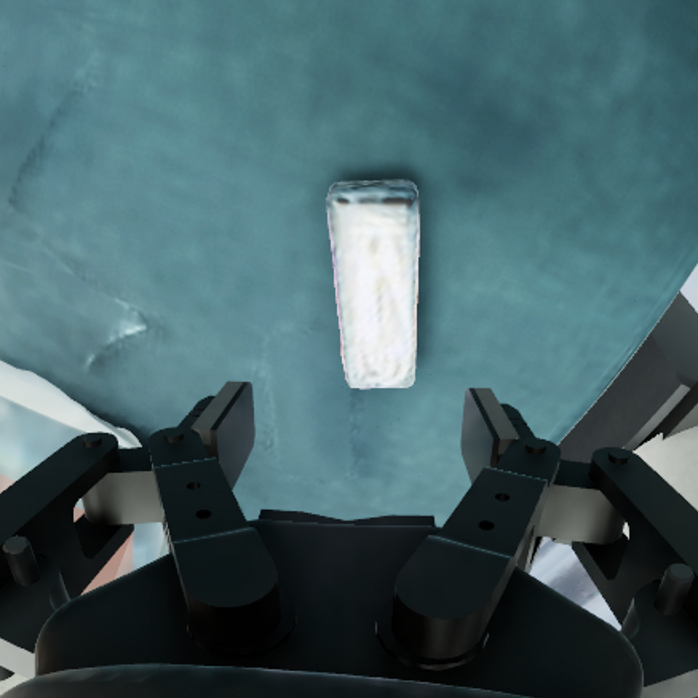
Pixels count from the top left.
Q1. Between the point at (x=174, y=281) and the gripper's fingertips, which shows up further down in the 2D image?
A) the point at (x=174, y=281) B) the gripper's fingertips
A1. B

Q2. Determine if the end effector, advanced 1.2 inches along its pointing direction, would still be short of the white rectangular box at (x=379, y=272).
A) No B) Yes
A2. B

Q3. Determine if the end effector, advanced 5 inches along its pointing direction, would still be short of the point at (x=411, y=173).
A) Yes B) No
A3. B

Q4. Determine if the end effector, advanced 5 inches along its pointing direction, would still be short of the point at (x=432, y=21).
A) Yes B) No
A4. B

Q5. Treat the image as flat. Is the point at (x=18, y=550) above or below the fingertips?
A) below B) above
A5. A

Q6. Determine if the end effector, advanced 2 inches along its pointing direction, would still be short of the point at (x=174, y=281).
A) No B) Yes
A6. B

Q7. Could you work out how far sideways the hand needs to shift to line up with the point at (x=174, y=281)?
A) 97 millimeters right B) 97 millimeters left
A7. B

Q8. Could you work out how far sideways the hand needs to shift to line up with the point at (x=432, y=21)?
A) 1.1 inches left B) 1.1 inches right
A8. B

